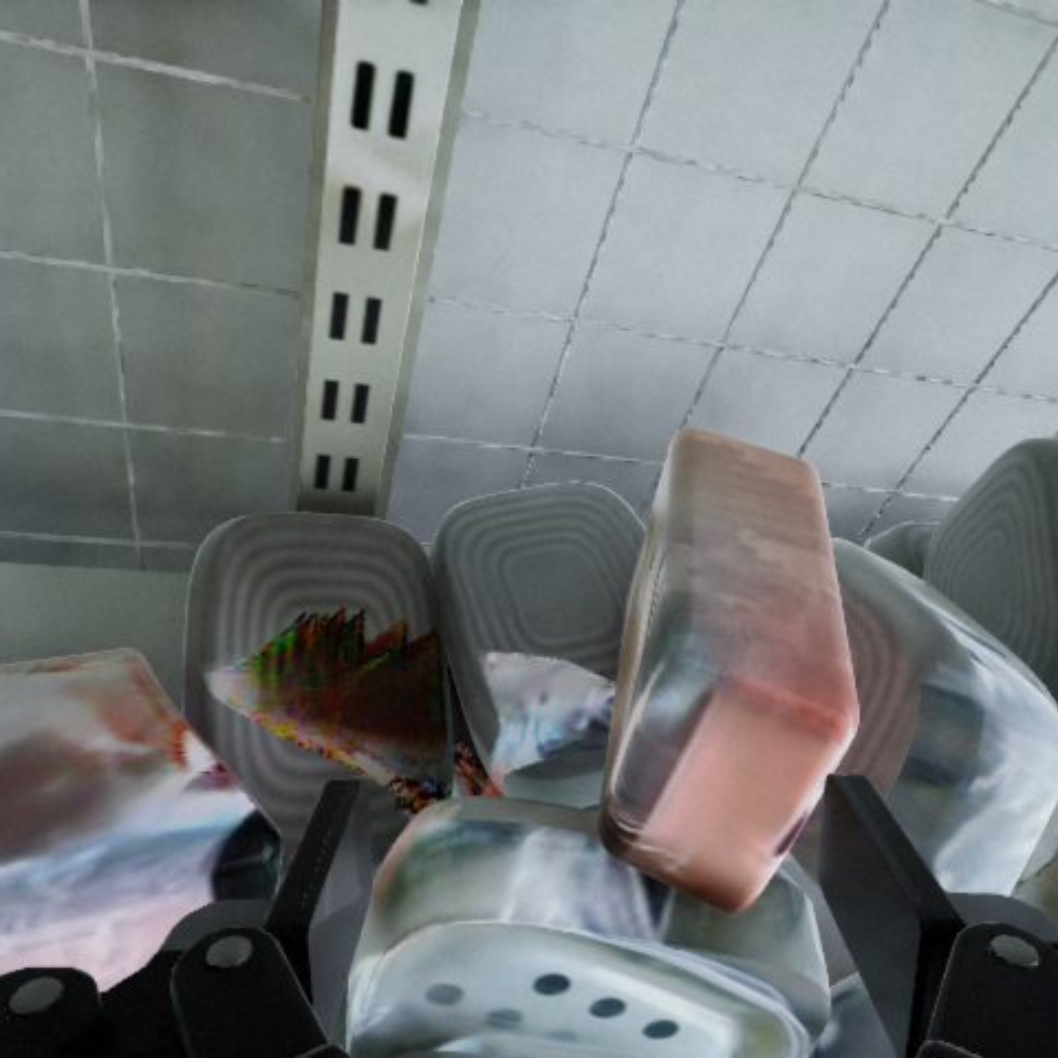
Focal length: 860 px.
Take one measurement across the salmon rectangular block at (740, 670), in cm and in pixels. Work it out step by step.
Real span ~ 12.3 cm
Edges: (709, 905), (771, 449)
Span in pixels = sqrt((771 - 709)**2 + (905 - 449)**2) = 460 px
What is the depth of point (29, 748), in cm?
23.4
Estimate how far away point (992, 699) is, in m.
0.217
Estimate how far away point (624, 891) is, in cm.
22.9
